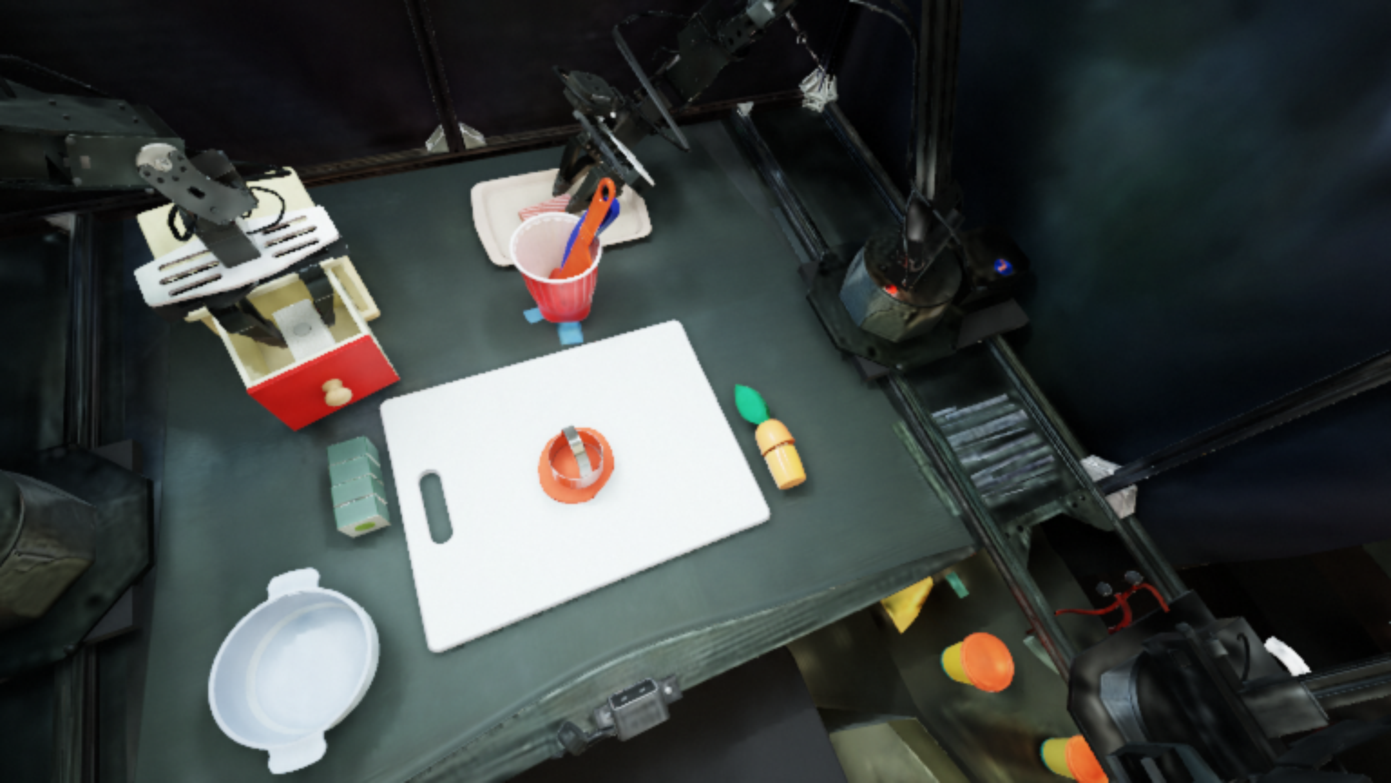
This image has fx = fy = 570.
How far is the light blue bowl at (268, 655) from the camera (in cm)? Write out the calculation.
Actual size ~ 12.5 cm
Opposite edges: (235, 625), (348, 714)
Size in the image = sqrt((348 - 235)**2 + (714 - 625)**2) = 144 px
Distance = focal length * actual size / size in the image = 570 * 12.5 / 144 = 49.5 cm
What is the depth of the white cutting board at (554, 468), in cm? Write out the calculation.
Actual size ~ 36.1 cm
Opposite edges: (405, 529), (718, 403)
Size in the image = sqrt((718 - 405)**2 + (529 - 403)**2) = 337 px
Distance = focal length * actual size / size in the image = 570 * 36.1 / 337 = 61.1 cm
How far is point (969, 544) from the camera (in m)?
0.661
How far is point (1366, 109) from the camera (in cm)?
48.5
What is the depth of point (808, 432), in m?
0.700
